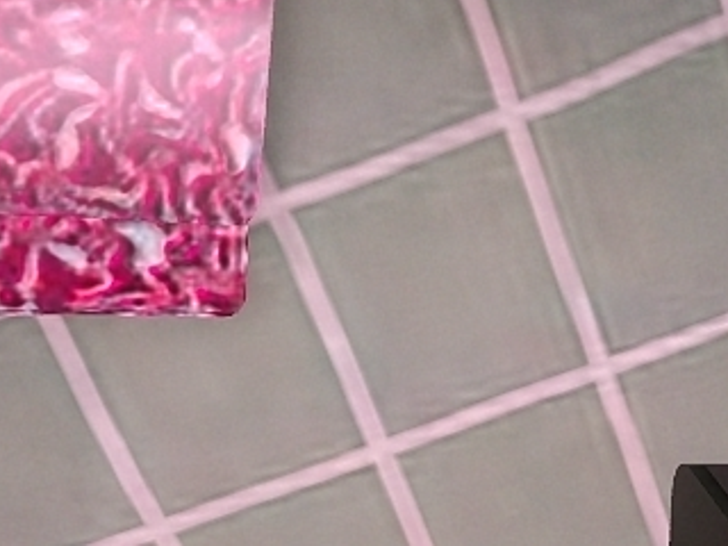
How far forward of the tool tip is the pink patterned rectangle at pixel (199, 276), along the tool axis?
8.8 centimeters

